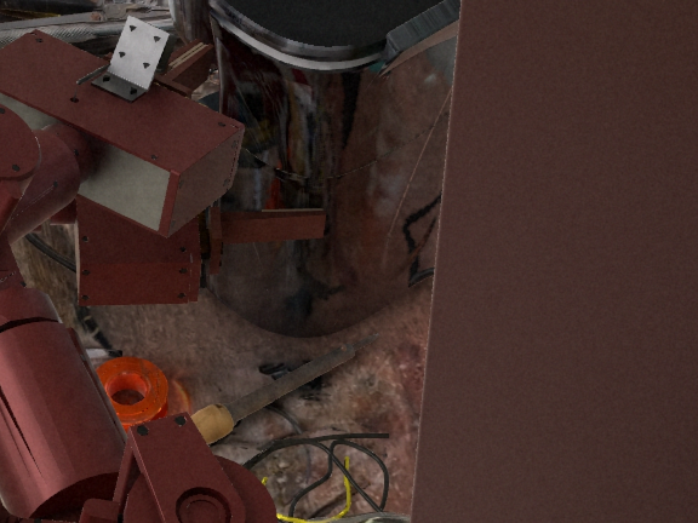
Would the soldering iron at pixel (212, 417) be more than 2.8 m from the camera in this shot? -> no
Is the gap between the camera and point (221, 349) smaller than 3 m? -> yes
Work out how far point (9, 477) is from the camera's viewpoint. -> around 1.39 m
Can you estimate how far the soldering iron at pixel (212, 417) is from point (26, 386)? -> around 0.47 m
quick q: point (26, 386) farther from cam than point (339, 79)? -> no
